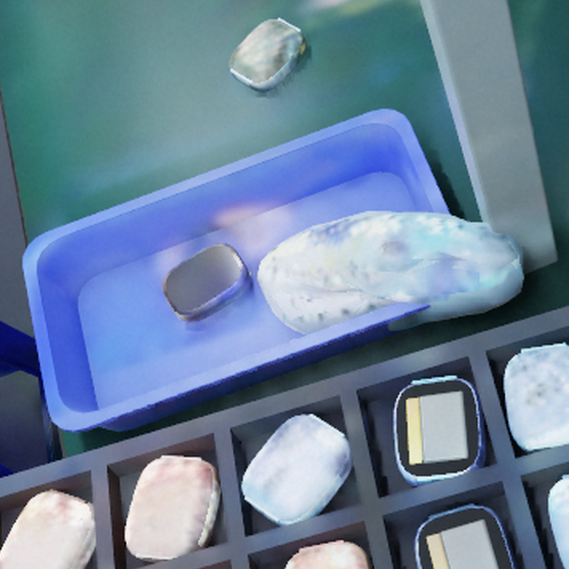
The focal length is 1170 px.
Question: Would you say the pinkish rounded block at (56, 550) or the grey rounded block at (189, 299) is farther from the camera?
Answer: The grey rounded block

Question: Would you say pixel (537, 322) or pixel (83, 139) is farther from the camera?
Answer: Pixel (83, 139)

Question: Would you say pixel (566, 19) or pixel (454, 261) is farther from the camera?
Answer: Pixel (566, 19)

Question: Would you say pixel (385, 264) or the dark rounded square gadget at (454, 443) is farther from the camera?
Answer: Pixel (385, 264)

Question: If I'm looking through this camera, how far away is pixel (483, 262) (centimetres)?
Answer: 66.8 centimetres

